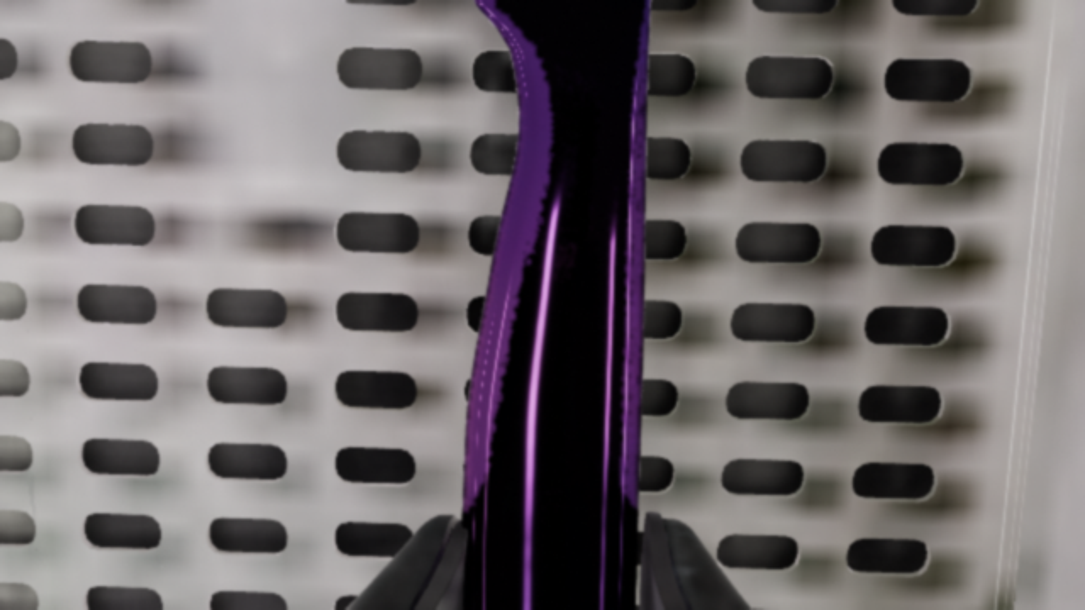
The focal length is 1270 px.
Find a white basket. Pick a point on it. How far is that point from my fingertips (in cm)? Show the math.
Where the fingertips would meet: at (550, 499), depth ≈ 14.4 cm
White basket: at (238, 112), depth ≈ 14.7 cm
Ahead = object depth − fingertip depth = 14.7 − 14.4 = 0.3 cm
Right of the fingertips ≈ -3.6 cm
Down from the fingertips ≈ -4.4 cm
Total distance = √(ahead² + right² + down²) = √(0.3² + (-3.6)² + (-4.4)²) = 5.7 cm
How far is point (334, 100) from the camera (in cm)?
14.6
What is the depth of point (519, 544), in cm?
14.1
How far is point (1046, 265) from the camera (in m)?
0.15
